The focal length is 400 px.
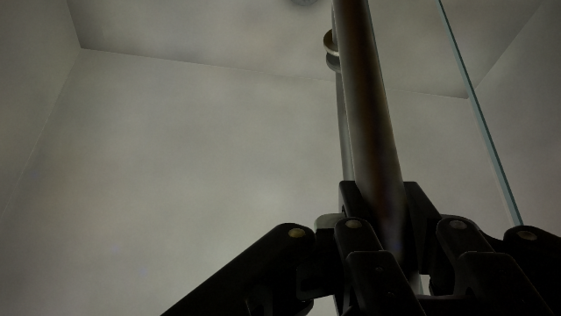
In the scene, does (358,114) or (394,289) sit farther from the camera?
(358,114)

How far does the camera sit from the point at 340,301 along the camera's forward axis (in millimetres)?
125

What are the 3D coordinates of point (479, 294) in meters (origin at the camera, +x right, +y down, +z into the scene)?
(0.046, 0.031, 0.092)

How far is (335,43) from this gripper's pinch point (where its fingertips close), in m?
0.153

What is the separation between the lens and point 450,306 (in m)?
0.093

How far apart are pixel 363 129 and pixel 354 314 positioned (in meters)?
0.093

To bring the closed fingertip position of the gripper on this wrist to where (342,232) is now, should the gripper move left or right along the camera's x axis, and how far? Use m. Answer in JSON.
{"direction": "left", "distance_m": 0.022}

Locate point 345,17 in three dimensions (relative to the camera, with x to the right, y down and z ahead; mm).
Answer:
(35, -75, 214)

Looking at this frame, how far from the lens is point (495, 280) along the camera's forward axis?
0.092 m

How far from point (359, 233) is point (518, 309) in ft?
0.151

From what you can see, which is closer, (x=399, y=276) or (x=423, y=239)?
(x=399, y=276)

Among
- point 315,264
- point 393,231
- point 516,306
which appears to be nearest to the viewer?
point 516,306

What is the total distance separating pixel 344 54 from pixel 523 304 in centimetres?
14.4

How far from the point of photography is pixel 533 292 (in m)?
0.088

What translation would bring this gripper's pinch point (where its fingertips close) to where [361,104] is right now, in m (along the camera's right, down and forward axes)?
(-0.005, -0.043, 0.004)

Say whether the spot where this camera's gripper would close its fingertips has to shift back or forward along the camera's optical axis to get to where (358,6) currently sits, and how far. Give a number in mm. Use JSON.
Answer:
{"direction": "forward", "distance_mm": 45}

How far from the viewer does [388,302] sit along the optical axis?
85 mm

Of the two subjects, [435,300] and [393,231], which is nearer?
[435,300]

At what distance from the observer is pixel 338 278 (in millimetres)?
124

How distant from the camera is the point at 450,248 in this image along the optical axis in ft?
0.374

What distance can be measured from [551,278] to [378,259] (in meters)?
0.063

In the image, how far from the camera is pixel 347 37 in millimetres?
205

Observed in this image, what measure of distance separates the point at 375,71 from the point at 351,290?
0.118 meters

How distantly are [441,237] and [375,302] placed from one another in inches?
1.87

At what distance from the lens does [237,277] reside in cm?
10.0

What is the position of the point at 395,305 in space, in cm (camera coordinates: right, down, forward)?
(2.4, 3.1, 8.4)

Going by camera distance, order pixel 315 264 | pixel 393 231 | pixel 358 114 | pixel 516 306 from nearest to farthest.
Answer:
pixel 516 306 → pixel 315 264 → pixel 393 231 → pixel 358 114
